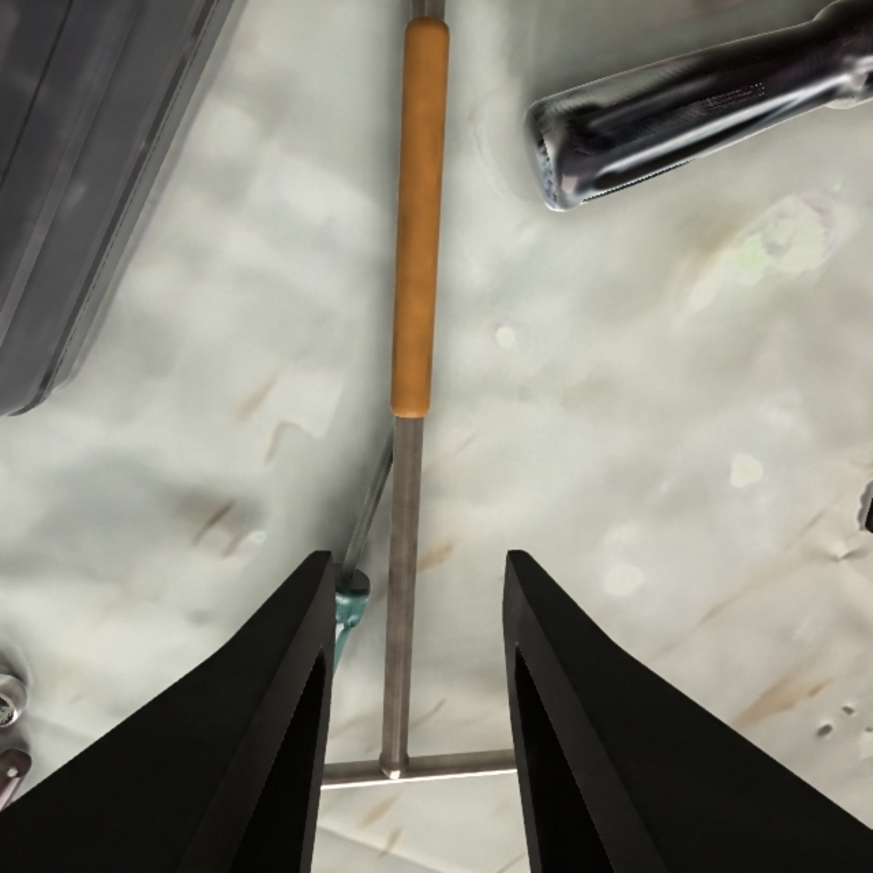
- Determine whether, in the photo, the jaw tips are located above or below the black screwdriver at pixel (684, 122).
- The jaw tips appear below the black screwdriver at pixel (684, 122) in the photo.
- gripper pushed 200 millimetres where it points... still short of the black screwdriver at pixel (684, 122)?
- no
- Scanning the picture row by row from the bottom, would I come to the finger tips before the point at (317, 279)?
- Yes.
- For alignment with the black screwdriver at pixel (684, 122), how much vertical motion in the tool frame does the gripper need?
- Around 57 millimetres up, I think.
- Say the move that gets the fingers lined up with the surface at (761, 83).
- Correction is 79 millimetres to the right and 64 millimetres up.
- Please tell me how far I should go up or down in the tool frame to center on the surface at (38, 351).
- You need 10 millimetres up.
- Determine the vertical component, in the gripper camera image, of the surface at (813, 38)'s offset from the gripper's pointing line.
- Looks like 73 millimetres up.
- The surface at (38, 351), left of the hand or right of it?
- Easy: left.
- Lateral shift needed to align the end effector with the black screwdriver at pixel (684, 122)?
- From here, 61 millimetres to the right.
